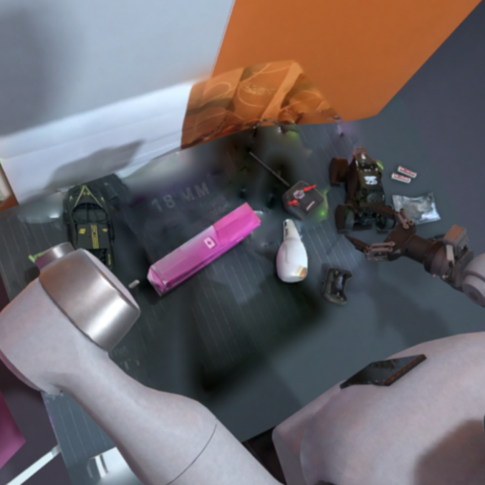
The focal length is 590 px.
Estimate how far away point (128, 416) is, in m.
0.501
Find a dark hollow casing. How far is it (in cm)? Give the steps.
Location: (334, 284)
Edge pixels: (331, 301), (339, 268)
Span in the image = √((339 - 331)² + (301 - 268)²) = 34 px
True span ≈ 7.9 cm
Distance = focal length · true span / span in the image = 590 · 7.9 / 34 = 137.1 cm
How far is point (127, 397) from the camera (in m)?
0.503
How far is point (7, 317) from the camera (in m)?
0.495
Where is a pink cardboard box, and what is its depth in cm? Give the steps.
Location: (196, 249)
Edge pixels: (151, 283), (254, 212)
Span in the image = √((254 - 151)² + (283 - 212)²) = 125 px
True span ≈ 26.5 cm
Distance = focal length · true span / span in the image = 590 · 26.5 / 125 = 125.1 cm
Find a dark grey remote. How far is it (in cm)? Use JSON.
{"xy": [299, 196], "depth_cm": 140.1}
